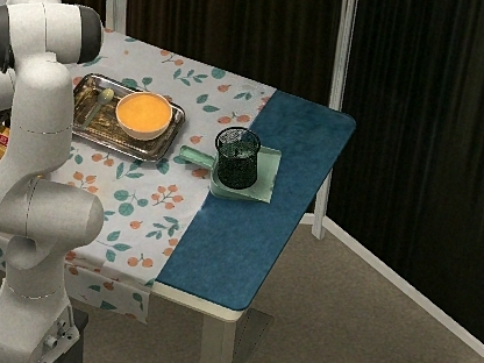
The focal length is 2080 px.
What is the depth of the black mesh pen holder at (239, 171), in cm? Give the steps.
True size ≈ 13.0 cm
Edges: (237, 126), (237, 189)
Apparent size = 189 − 126 = 63 px
Depth = focal length × true size / apparent size = 2080 × 13.0 / 63 = 429.2 cm
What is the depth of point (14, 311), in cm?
391.2
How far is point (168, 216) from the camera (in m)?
4.249
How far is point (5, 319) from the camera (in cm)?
391.5
